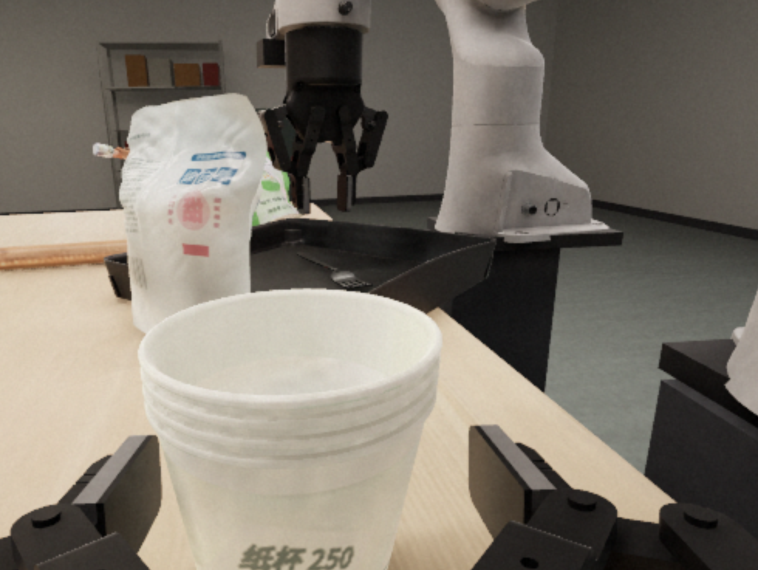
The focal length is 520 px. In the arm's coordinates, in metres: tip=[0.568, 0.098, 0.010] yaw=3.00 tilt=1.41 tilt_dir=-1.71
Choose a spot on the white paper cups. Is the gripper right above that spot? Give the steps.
White paper cups: at (350, 378)
Where the gripper would land: (317, 559)
Gap right in the picture ≈ 0.013 m
Gap up in the picture ≈ 0.024 m
Picture right, in the arm's axes = (cos(yaw), sin(yaw)) = (cos(3.00), sin(3.00)) = (-0.990, 0.141)
Picture up, in the arm's axes = (-sin(yaw), cos(yaw)) = (-0.141, -0.990)
Move = gap right × picture right + gap up × picture up = 0.013 × (-0.990, 0.141) + 0.024 × (-0.141, -0.990) = (-0.016, -0.022) m
Target = tip + move = (0.568, 0.098) + (-0.016, -0.022) = (0.552, 0.076) m
Length of the move = √((-0.016)² + (-0.022)²) = 0.027 m
Lined up (within 0.02 m)? 0.027 ≥ 0.02, so no
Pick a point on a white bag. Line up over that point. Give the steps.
White bag: at (177, 240)
Where the gripper would land: (317, 559)
Gap right in the picture ≈ -0.085 m
Gap up in the picture ≈ 0.193 m
Picture right, in the arm's axes = (cos(yaw), sin(yaw)) = (cos(3.00), sin(3.00)) = (-0.990, 0.141)
Picture up, in the arm's axes = (-sin(yaw), cos(yaw)) = (-0.141, -0.990)
Move = gap right × picture right + gap up × picture up = -0.085 × (-0.990, 0.141) + 0.193 × (-0.141, -0.990) = (0.057, -0.203) m
Target = tip + move = (0.568, 0.098) + (0.057, -0.203) = (0.625, -0.105) m
Length of the move = √(0.057² + (-0.203)²) = 0.211 m
Lined up already (within 0.02 m)? 0.211 ≥ 0.02, so no
